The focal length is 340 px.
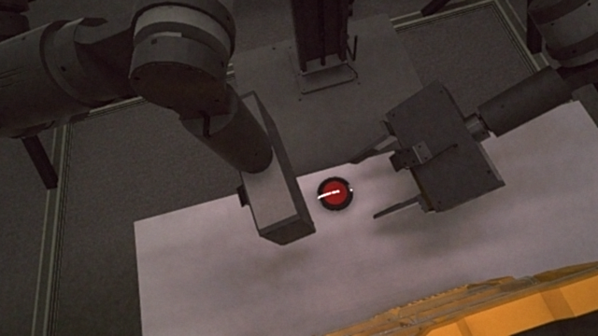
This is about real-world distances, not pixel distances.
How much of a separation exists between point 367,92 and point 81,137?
3.999 ft

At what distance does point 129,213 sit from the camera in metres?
1.295

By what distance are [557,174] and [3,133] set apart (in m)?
0.740

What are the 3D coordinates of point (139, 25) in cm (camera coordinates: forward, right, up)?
(20.3, -9.5, 8.5)

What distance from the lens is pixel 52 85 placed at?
0.770ft

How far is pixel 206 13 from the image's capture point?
0.671 ft

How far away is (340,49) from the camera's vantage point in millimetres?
966

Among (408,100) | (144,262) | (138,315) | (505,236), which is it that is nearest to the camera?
(408,100)

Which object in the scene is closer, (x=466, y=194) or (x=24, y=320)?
(x=466, y=194)

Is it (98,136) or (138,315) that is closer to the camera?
(138,315)

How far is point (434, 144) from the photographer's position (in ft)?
1.458

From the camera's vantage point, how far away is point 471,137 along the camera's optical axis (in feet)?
1.367

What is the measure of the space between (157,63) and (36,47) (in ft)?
0.358

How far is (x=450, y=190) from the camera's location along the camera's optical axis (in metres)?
0.429

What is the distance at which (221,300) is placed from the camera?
1.708ft

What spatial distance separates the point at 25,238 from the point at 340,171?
1356 mm

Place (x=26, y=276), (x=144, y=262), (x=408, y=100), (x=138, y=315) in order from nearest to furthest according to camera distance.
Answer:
(x=408, y=100) → (x=144, y=262) → (x=138, y=315) → (x=26, y=276)

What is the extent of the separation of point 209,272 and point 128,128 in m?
1.128

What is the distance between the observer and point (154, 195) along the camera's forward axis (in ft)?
4.307

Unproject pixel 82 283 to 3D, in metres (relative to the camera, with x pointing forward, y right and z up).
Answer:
(1.212, -0.774, -0.413)

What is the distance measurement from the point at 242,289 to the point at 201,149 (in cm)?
93.7

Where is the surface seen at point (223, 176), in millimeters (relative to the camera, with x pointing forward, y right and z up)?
(1314, -292, -34)
